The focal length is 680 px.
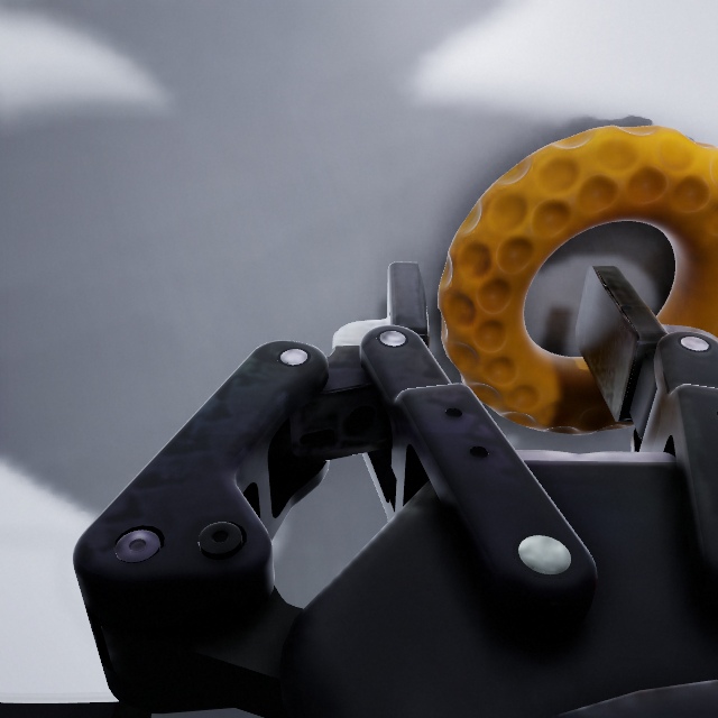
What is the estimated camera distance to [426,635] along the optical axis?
7.5 centimetres

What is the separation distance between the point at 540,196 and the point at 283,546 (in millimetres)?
148

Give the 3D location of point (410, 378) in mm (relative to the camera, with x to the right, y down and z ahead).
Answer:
(9, 3, 115)

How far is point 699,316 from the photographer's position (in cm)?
18.0

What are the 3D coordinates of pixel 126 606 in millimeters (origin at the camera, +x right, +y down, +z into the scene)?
(-27, 29, 80)

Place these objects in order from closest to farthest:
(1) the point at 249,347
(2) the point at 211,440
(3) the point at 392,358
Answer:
(2) the point at 211,440 → (3) the point at 392,358 → (1) the point at 249,347

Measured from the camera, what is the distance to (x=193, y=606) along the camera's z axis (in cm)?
8.1

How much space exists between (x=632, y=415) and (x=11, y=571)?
21.1cm

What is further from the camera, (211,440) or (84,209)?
(84,209)

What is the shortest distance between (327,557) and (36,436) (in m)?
0.10

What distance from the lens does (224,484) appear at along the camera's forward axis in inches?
3.65

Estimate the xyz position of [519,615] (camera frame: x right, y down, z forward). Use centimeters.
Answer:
(1.8, 2.8, 7.5)

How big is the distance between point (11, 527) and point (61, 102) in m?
0.14

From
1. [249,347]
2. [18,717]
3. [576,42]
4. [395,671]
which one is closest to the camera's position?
[395,671]

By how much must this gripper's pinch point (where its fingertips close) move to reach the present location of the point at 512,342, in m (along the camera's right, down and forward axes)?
(0.005, 0.012, 0.005)

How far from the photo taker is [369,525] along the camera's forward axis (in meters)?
0.24

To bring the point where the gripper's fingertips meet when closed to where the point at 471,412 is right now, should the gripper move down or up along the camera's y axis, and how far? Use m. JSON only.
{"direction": "down", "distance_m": 0.024}

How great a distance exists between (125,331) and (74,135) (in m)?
0.05

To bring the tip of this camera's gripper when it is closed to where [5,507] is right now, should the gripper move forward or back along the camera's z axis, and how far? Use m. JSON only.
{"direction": "forward", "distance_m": 0.050}

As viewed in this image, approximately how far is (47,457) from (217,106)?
0.399ft

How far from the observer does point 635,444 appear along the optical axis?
0.14 meters

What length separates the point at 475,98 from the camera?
0.17 m

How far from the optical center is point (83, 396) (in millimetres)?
204

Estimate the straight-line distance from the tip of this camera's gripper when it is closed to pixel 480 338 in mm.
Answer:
12

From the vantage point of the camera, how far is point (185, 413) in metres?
0.21

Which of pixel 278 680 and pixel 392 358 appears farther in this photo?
pixel 392 358

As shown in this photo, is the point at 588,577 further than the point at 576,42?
No
